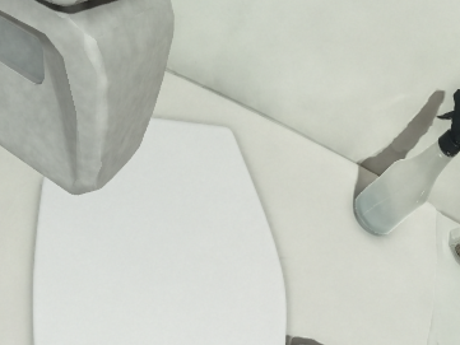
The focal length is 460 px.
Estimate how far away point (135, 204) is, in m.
0.56
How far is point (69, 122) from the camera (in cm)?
13.3
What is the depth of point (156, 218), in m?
0.56
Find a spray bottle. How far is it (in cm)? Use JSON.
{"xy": [403, 200], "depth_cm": 59.9}
